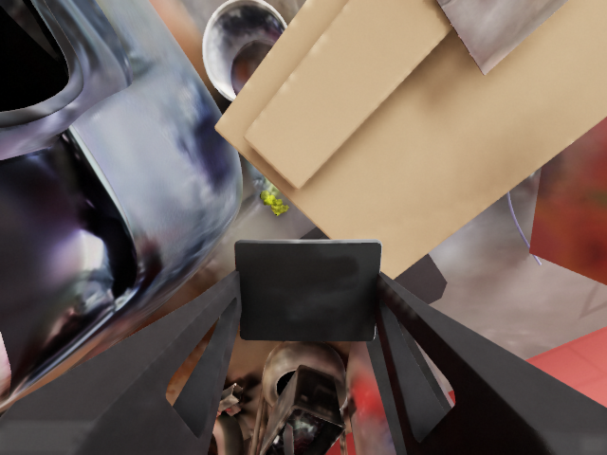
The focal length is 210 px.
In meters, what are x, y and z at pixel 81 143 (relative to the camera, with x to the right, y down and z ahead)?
(-0.296, -0.112, 0.277)

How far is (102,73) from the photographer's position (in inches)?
14.98

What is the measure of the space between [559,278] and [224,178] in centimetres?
186.5

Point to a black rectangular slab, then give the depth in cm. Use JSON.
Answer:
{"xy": [294, 303], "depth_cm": 10.6}

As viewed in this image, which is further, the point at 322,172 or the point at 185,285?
the point at 185,285

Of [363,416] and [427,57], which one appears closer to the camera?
[427,57]

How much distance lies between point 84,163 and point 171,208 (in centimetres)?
12.0

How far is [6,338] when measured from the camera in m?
0.269

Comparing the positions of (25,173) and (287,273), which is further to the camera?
(25,173)

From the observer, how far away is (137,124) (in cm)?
33.8

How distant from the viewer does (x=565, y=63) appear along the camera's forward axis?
204 millimetres

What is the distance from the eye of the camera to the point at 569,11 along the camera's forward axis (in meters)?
0.193

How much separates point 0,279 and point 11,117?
201 millimetres

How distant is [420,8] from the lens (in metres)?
0.174

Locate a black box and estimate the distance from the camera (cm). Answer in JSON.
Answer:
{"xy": [303, 388], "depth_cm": 112.2}

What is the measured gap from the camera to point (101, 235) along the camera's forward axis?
0.328m

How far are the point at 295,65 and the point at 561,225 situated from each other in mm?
1437

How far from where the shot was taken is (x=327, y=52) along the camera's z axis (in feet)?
0.614

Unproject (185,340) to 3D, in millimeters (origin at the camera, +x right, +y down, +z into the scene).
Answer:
(-34, 33, 60)
